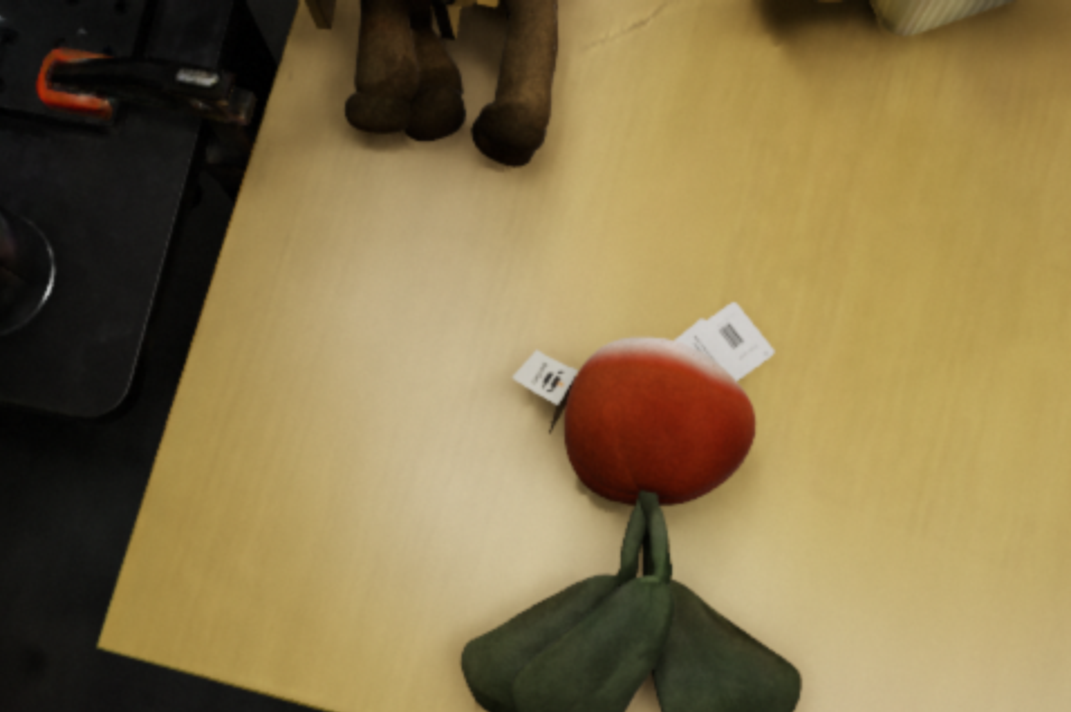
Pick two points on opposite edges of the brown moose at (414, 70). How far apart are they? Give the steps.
Physical span ~ 5.0 cm
Endpoints: (356, 70), (459, 70)
Span in pixels = 459 - 356 = 103 px
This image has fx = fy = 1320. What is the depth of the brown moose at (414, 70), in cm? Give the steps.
Distance = focal length * physical span / span in pixels = 1320 * 5.0 / 103 = 64.1 cm
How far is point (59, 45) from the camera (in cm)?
66.7
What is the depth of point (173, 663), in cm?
61.9
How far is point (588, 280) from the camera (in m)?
0.640
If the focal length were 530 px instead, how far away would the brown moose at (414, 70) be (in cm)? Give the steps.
Distance = focal length * physical span / span in pixels = 530 * 5.0 / 103 = 25.7 cm
